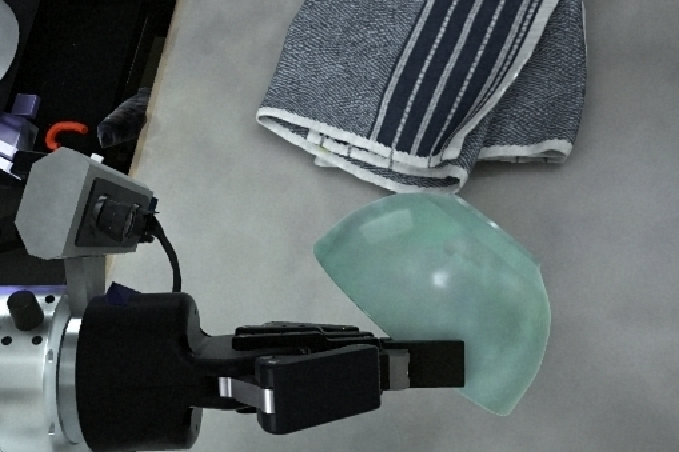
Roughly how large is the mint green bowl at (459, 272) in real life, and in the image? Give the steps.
Real size: about 12.4 cm
Opposite edges: (354, 209), (541, 360)
Apparent size = sqrt((541 - 354)^2 + (360 - 209)^2) = 240 px
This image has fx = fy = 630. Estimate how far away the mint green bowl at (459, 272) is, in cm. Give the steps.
Depth = focal length * real size / apparent size = 630 * 12.4 / 240 = 32.5 cm
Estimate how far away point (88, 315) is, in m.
0.284
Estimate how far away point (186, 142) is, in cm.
66.1
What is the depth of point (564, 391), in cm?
49.6
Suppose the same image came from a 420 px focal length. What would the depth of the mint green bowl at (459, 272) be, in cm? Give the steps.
Depth = focal length * real size / apparent size = 420 * 12.4 / 240 = 21.7 cm
